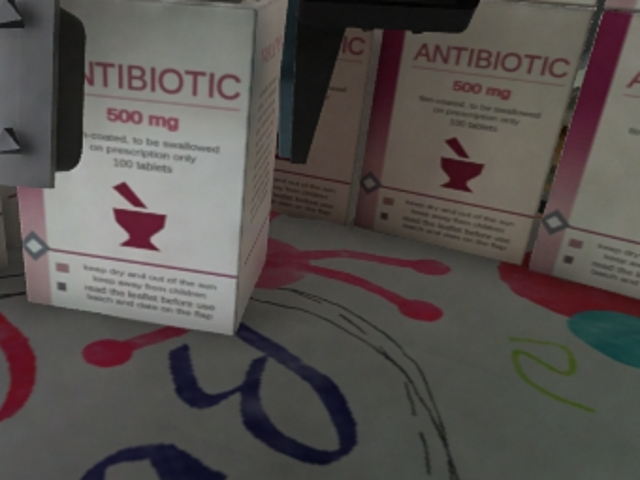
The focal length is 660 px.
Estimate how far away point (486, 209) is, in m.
0.26
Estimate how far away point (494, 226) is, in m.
0.26
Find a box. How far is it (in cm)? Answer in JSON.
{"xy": [460, 166], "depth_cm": 25.4}
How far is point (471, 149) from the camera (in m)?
0.25
